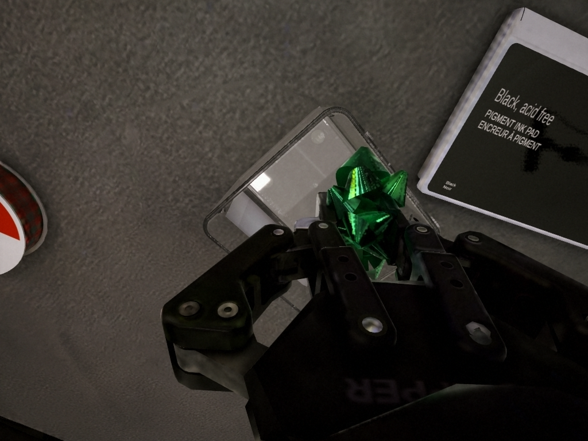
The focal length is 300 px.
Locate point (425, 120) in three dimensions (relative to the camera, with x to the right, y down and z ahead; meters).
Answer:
(0.094, -0.072, 0.219)

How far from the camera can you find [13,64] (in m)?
0.198

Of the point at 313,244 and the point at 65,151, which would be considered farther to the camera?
the point at 65,151

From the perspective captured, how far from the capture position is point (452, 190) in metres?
0.225

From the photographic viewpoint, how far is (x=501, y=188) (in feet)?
0.738

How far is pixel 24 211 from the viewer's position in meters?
0.229

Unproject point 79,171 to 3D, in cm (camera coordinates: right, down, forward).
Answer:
(-16.4, -3.7, 23.2)

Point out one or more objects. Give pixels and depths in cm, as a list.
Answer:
- green bow (355, 186): 13.4 cm

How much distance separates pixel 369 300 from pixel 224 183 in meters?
0.181

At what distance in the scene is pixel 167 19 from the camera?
18.9cm

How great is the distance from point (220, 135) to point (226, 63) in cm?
4.8

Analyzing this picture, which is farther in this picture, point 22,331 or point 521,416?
point 22,331

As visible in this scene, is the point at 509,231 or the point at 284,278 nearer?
the point at 284,278

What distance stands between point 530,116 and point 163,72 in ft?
0.804

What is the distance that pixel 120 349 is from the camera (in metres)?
0.325

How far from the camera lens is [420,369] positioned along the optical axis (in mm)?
70

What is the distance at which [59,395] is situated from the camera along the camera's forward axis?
0.359 meters
